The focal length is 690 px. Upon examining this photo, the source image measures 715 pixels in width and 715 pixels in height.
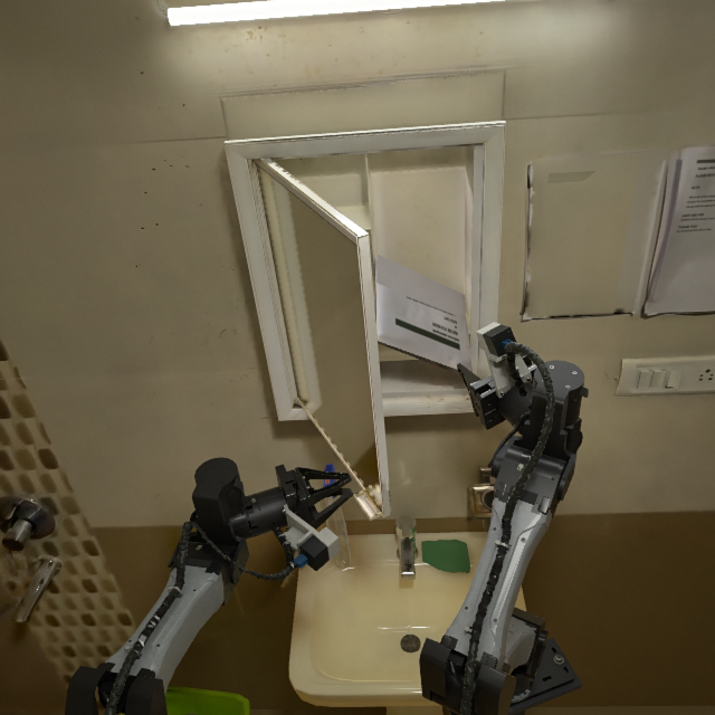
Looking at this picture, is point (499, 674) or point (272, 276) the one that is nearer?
point (499, 674)

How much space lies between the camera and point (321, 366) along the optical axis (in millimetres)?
1044

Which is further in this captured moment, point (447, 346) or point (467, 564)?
point (467, 564)

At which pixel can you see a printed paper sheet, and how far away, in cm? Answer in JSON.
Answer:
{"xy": [406, 303], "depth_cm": 107.8}

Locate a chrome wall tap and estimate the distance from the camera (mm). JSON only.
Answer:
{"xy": [16, 509], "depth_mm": 1571}

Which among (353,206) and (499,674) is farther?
(353,206)

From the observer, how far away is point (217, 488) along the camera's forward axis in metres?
0.88

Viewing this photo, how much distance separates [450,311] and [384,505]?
345mm

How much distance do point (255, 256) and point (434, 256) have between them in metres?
0.31

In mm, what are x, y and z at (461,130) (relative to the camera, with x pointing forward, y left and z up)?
(929, -141, 306)

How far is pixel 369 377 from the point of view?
0.87 meters

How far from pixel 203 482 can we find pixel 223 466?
0.114ft

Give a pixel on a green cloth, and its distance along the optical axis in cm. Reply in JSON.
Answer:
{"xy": [451, 551], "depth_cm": 154.0}

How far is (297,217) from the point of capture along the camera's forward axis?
2.969ft

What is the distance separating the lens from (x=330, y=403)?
1.07 meters

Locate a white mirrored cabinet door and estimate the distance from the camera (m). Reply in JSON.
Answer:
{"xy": [334, 305], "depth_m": 0.892}

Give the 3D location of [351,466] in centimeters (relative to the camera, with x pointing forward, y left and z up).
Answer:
(108.1, 1.0, -17.1)

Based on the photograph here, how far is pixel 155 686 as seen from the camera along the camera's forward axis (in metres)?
0.68

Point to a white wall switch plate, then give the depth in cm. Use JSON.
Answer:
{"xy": [694, 366], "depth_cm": 127.7}

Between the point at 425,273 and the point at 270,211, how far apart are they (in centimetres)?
31.2

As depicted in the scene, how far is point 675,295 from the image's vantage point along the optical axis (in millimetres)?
1189

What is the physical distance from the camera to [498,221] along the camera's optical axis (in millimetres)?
1005
